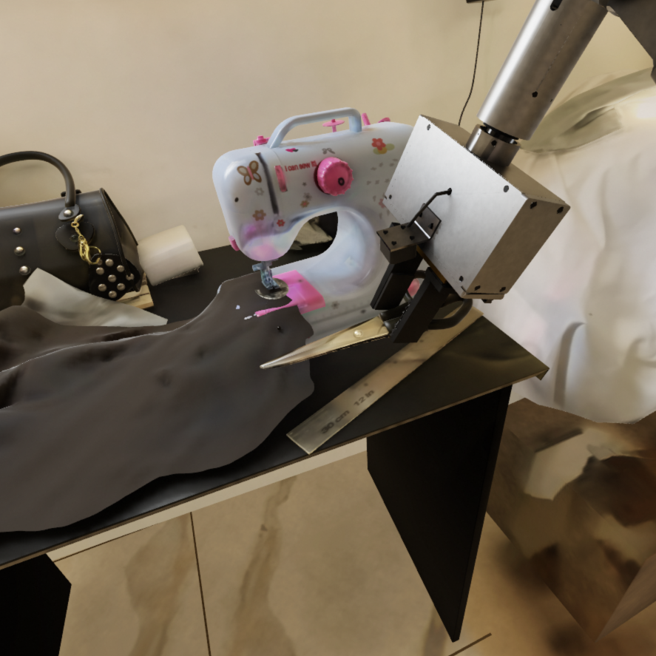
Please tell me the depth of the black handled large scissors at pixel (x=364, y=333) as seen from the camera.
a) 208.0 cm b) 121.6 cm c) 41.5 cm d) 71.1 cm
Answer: c
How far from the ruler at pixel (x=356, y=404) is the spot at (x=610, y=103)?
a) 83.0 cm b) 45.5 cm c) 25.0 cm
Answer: a
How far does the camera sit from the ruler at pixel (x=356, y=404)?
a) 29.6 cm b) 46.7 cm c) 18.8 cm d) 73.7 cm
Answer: b
